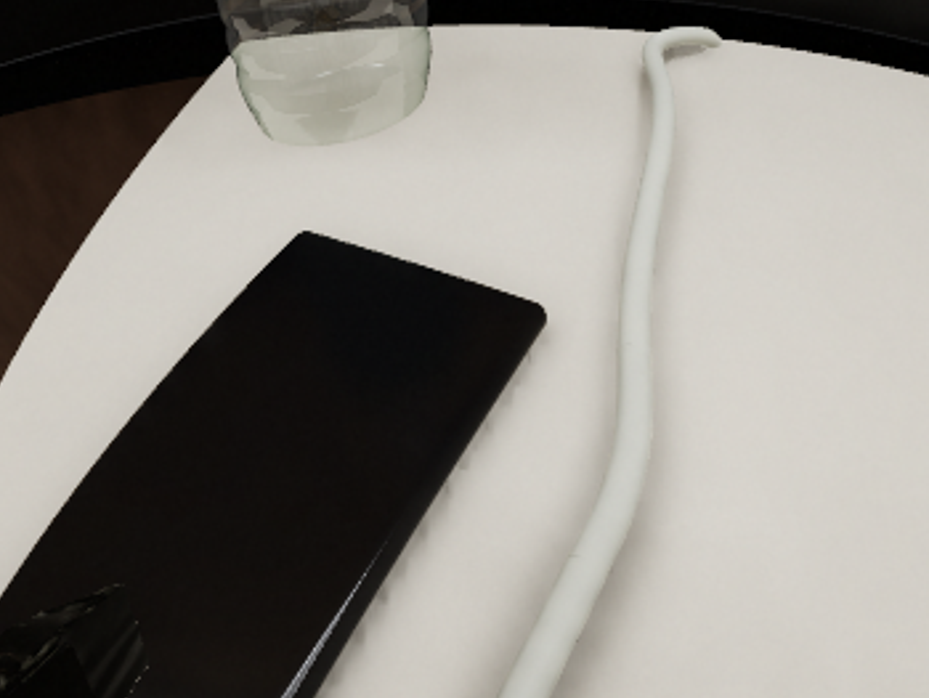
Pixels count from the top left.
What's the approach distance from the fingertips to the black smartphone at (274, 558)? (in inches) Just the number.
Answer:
1.8
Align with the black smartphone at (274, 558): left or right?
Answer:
left
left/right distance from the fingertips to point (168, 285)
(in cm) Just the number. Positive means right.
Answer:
-11.1
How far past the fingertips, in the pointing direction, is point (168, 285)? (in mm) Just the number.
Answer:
118
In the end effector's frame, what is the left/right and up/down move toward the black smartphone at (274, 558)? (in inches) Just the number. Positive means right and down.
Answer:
[-2.1, 0.6]
